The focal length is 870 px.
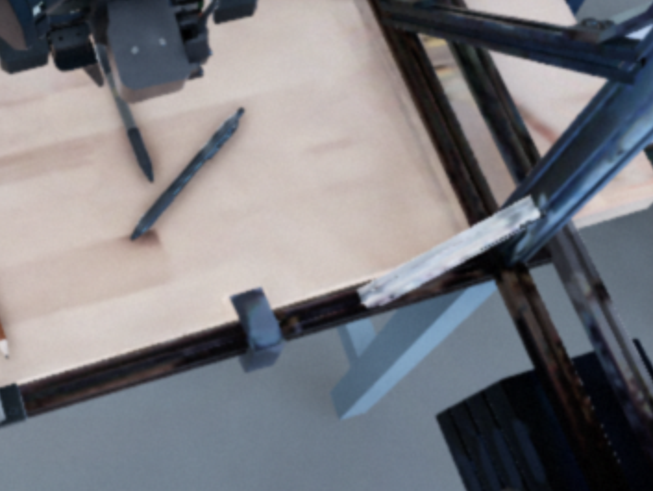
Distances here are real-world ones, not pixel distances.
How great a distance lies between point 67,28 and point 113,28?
0.058m

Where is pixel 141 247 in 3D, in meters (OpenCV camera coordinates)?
(-0.143, 0.001, 0.665)

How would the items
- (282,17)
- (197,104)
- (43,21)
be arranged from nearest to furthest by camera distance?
(43,21) < (197,104) < (282,17)

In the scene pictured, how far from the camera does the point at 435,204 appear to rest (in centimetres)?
73.2

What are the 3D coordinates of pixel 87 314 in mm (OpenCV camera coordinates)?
(-178, 51, 635)

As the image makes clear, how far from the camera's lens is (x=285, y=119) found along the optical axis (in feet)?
2.418

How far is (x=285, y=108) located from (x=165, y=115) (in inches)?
3.98

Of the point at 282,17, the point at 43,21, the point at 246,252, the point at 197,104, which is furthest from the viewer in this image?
the point at 282,17

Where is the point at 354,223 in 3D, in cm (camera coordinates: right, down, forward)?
(2.1, -1.7, 71.0)

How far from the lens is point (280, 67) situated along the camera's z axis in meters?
0.757

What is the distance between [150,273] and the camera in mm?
658

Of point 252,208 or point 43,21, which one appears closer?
point 43,21

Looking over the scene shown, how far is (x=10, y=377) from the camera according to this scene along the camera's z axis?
1.983 ft

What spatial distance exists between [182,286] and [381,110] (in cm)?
23.5

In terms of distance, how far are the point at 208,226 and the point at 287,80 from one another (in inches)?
6.09

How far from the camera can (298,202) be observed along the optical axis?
0.708m

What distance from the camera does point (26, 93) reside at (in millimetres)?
699

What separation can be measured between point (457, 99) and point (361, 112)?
0.089 m

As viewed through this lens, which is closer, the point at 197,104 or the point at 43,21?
the point at 43,21

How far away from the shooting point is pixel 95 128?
2.292 feet

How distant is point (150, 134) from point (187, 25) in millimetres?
183

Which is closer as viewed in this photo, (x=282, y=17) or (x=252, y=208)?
(x=252, y=208)

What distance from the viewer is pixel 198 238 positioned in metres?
0.678
